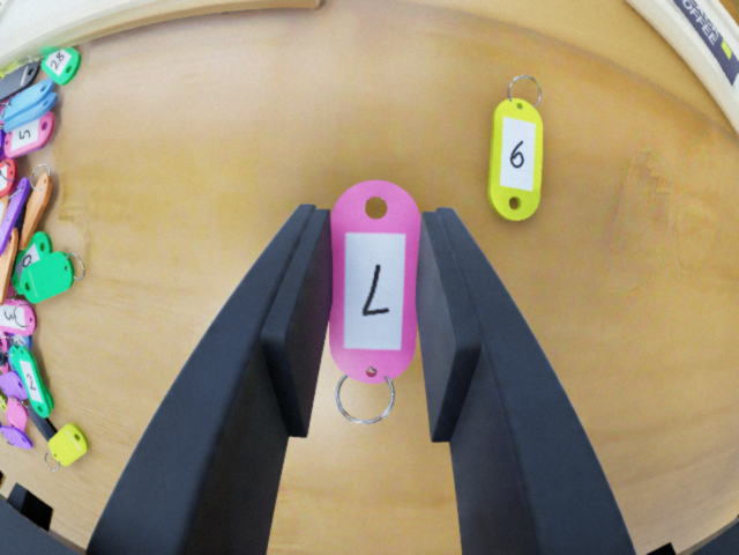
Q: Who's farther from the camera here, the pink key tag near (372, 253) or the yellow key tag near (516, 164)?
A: the yellow key tag
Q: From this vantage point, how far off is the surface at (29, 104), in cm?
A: about 10.5cm
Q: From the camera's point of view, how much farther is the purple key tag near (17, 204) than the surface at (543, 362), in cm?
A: about 8.1cm
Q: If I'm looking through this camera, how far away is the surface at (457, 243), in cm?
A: about 5.6cm
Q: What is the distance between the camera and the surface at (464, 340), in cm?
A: about 3.7cm
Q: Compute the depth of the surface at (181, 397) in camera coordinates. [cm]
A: about 2.8cm
